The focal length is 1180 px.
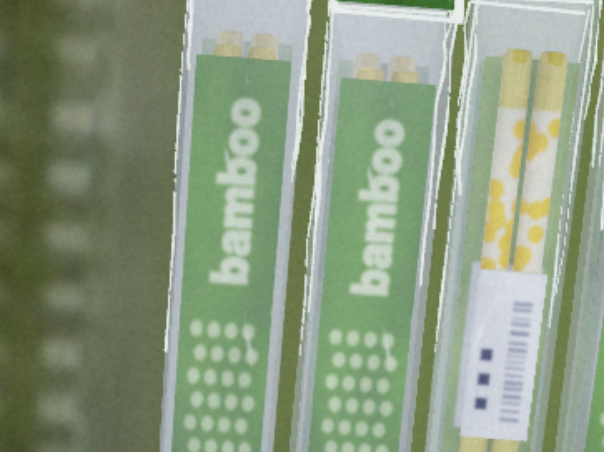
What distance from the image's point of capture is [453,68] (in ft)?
0.835

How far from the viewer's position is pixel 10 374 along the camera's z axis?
10.58 inches

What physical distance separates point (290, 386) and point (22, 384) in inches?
2.42

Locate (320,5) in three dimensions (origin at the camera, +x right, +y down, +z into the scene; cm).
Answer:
(0.4, -4.7, 25.1)

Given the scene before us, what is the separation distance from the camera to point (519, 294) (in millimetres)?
243

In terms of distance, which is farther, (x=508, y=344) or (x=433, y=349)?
(x=433, y=349)

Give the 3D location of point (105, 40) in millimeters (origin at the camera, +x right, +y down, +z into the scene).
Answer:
(-42, -40, 253)

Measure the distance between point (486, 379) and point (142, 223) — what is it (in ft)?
0.270

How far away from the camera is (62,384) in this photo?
0.884 feet

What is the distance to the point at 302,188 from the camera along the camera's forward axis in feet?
0.853

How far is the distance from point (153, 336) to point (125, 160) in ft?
0.134

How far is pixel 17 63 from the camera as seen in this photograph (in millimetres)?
254

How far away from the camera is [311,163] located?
0.849ft

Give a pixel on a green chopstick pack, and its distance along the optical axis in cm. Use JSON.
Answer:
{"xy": [245, 191], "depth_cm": 23.8}

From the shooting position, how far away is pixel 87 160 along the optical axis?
0.258 meters

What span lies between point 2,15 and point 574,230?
0.134 m
